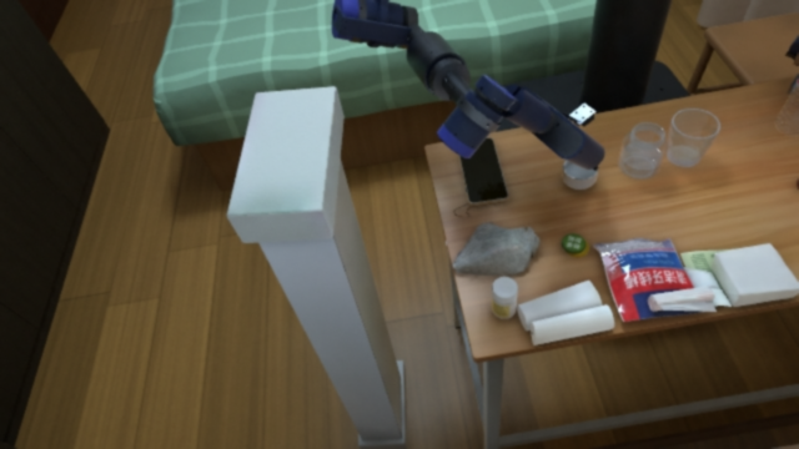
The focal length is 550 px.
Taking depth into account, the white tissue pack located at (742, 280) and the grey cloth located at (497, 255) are 36.6 centimetres apart.
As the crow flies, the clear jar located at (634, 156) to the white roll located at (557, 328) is 36.5 centimetres.
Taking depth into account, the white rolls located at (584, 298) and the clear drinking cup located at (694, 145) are 36.1 centimetres apart.
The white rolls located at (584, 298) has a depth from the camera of 85.5 centimetres.
